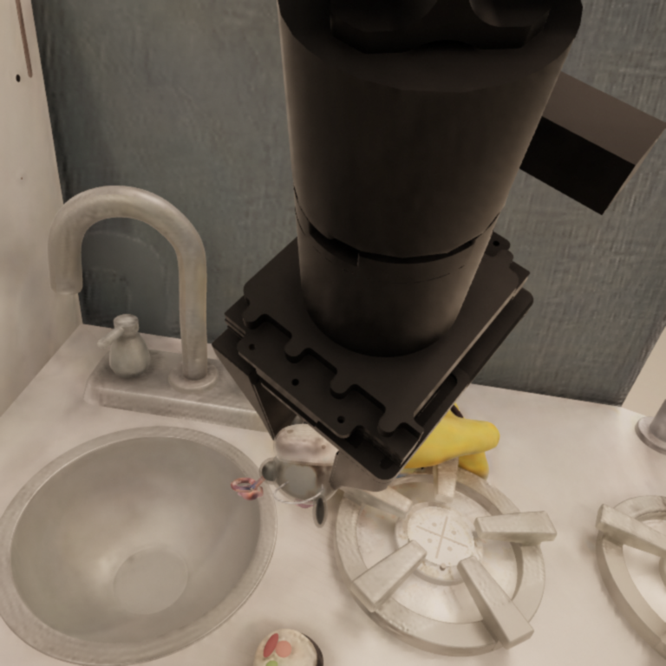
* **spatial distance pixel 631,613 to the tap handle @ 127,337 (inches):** 15
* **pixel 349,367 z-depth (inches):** 7
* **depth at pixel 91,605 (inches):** 13
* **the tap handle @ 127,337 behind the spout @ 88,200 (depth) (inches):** 3
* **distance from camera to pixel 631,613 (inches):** 12
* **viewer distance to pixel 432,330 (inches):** 7
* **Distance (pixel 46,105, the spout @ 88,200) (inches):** 4
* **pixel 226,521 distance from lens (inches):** 15
